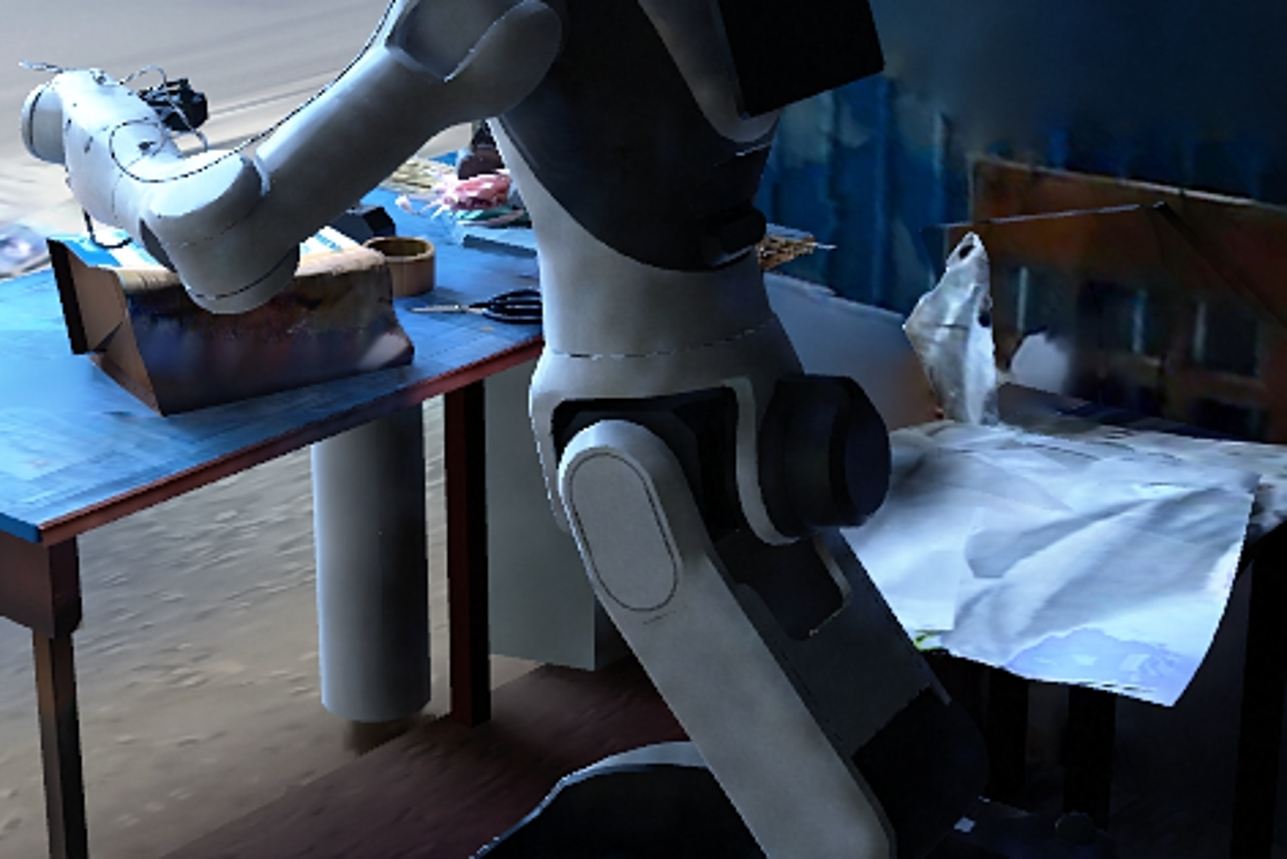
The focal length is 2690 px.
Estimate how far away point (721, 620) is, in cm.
251.3
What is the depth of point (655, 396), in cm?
258.4
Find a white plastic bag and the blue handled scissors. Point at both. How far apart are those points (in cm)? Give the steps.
White plastic bag: at (955, 301), depth ≈ 325.0 cm
Blue handled scissors: at (513, 306), depth ≈ 297.9 cm
Gap in the image plane ≈ 53.2 cm
Depth gap = 325.0 - 297.9 = 27.1 cm
Straight-line distance = √(gap in the image plane² + depth gap²) = √(53.2² + 27.1²) = 59.7 cm
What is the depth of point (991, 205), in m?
3.512
